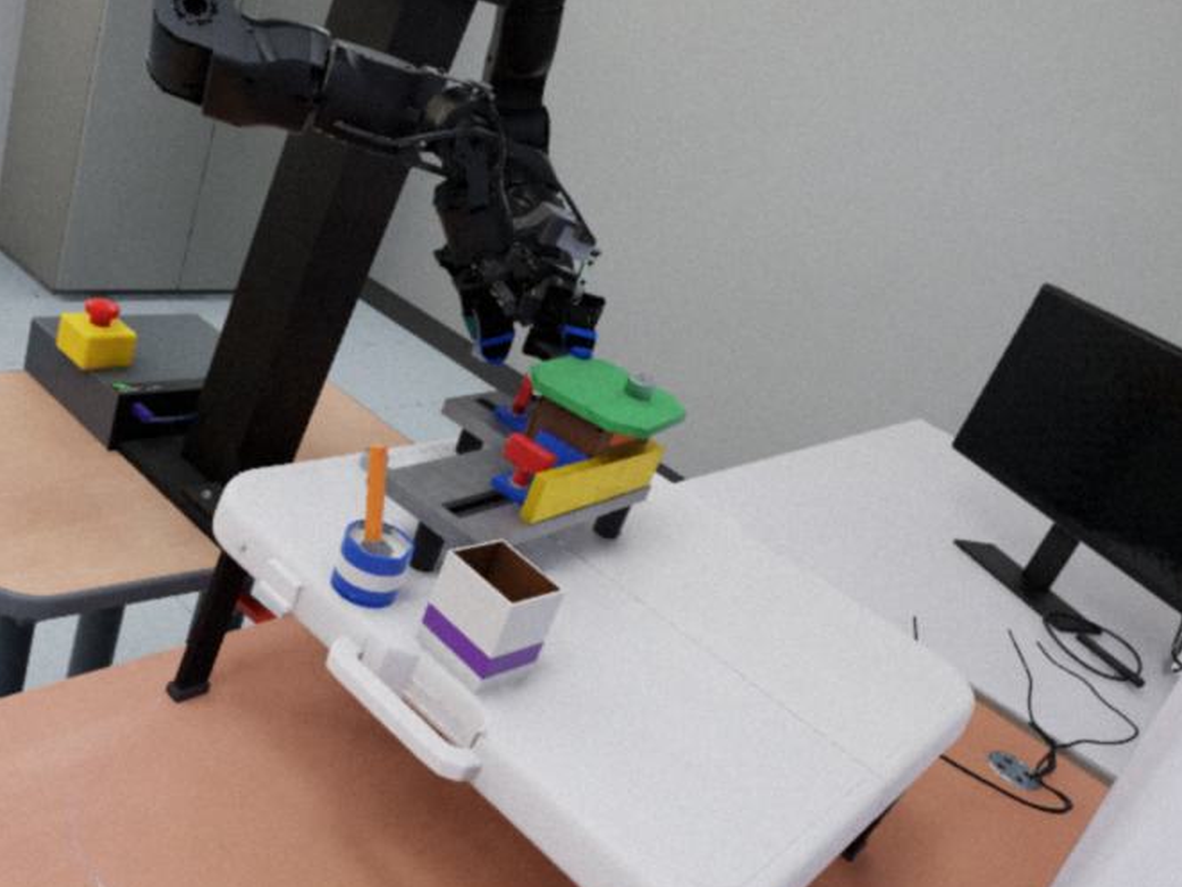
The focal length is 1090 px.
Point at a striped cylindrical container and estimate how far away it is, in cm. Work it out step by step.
Location: (356, 587)
Endpoints: (337, 552), (405, 575)
Apparent size = √((405 - 337)² + (575 - 552)²) = 72 px
Physical size ≈ 5.2 cm
Depth = focal length · physical size / apparent size = 1090 · 5.2 / 72 = 78.7 cm
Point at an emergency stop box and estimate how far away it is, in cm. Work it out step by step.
Location: (104, 342)
Endpoints: (57, 334), (135, 334)
Apparent size = 135 - 57 = 78 px
Physical size ≈ 9.1 cm
Depth = focal length · physical size / apparent size = 1090 · 9.1 / 78 = 127.2 cm
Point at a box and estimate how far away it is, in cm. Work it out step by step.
Location: (480, 583)
Endpoints: (459, 680), (515, 550)
Apparent size = √((515 - 459)² + (680 - 550)²) = 142 px
Physical size ≈ 9.9 cm
Depth = focal length · physical size / apparent size = 1090 · 9.9 / 142 = 76.0 cm
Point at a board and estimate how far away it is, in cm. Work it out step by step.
Location: (596, 383)
Endpoints: (542, 361), (668, 428)
Apparent size = √((668 - 542)² + (428 - 361)²) = 143 px
Physical size ≈ 12.5 cm
Depth = focal length · physical size / apparent size = 1090 · 12.5 / 143 = 95.3 cm
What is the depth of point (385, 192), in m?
1.111
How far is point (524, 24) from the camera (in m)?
1.127
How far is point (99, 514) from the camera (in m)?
1.153
